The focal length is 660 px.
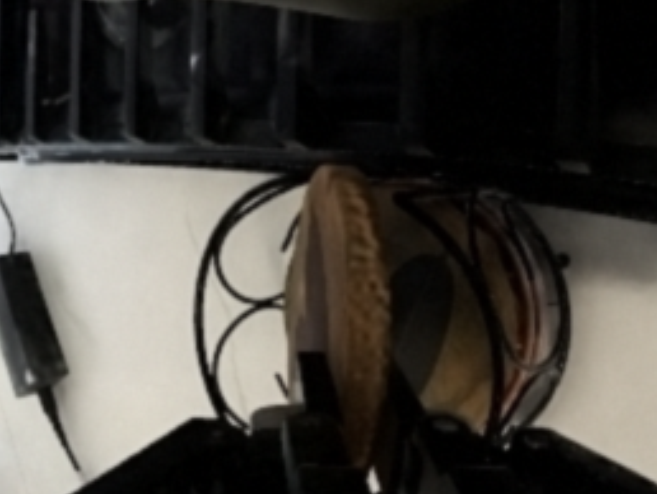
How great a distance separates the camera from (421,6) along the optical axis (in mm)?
205

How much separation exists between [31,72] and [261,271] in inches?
8.97

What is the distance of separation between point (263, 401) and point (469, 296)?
163mm

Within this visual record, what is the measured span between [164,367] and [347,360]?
0.278 meters

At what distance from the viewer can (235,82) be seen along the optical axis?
1.184ft

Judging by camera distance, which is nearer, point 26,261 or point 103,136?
point 103,136

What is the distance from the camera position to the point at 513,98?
0.256 meters

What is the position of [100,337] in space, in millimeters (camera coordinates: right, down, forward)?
(-160, 62, 443)

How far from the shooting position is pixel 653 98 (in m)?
0.223

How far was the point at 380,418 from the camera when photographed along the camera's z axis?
14.6cm

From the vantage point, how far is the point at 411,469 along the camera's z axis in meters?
0.127

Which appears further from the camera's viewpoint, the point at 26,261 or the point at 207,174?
the point at 26,261

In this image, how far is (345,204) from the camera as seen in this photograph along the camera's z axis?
0.159m

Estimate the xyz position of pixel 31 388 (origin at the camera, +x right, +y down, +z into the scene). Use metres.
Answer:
(-0.231, 0.107, 0.472)

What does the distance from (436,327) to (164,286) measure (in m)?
0.212

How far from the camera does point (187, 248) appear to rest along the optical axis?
1.213 ft
